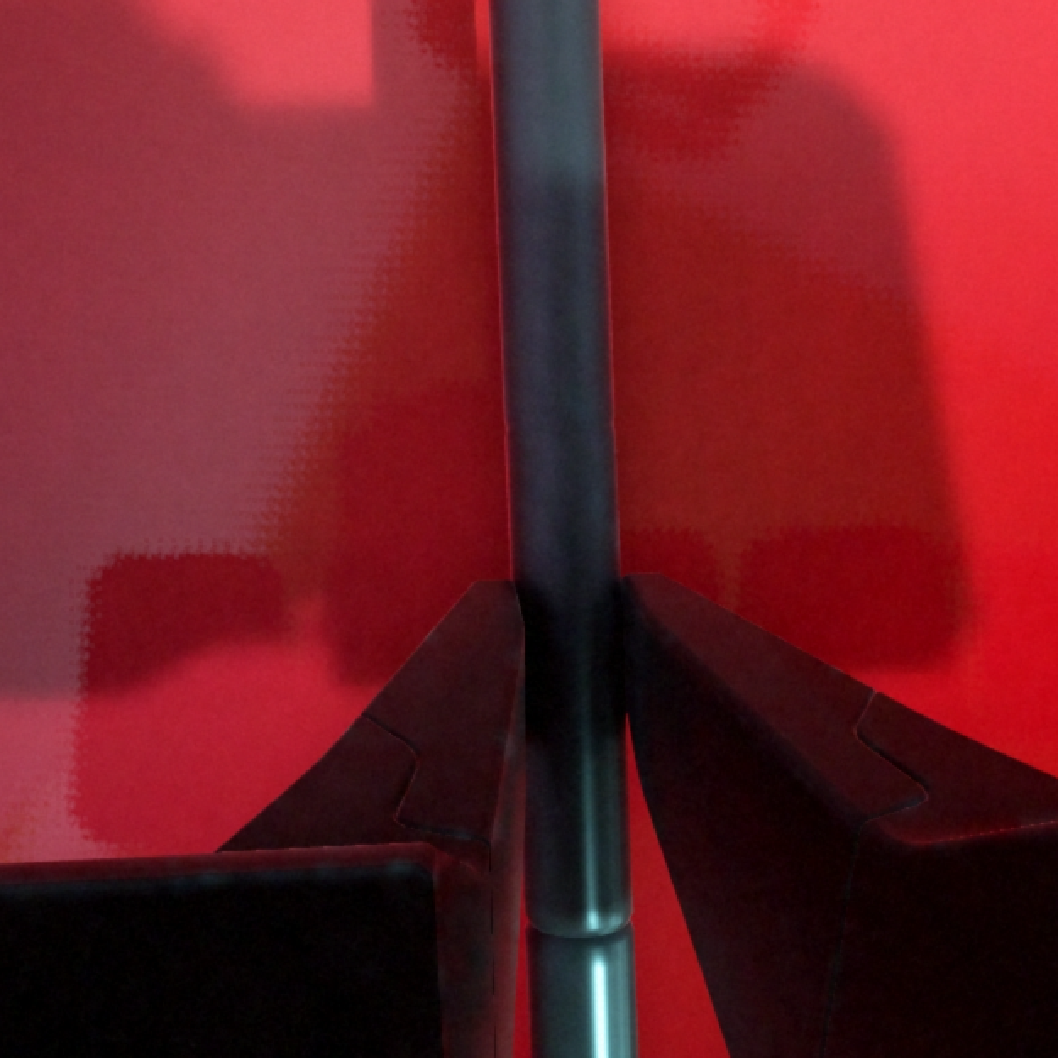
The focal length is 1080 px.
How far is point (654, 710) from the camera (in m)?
0.10
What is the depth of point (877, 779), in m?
0.06
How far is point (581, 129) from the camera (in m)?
0.10
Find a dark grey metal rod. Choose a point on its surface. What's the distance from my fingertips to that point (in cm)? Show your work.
Where the fingertips would meet: pixel (554, 626), depth: about 11.1 cm
Dark grey metal rod: pixel (561, 765), depth: about 10.4 cm
Ahead = object depth - fingertip depth = 10.4 - 11.1 = -0.7 cm
Right of the fingertips: about 0.0 cm
Down from the fingertips: about 1.3 cm
Distance = sqrt(ahead^2 + right^2 + down^2) = sqrt((-0.7)^2 + 0.0^2 + 1.3^2) = 1.5 cm
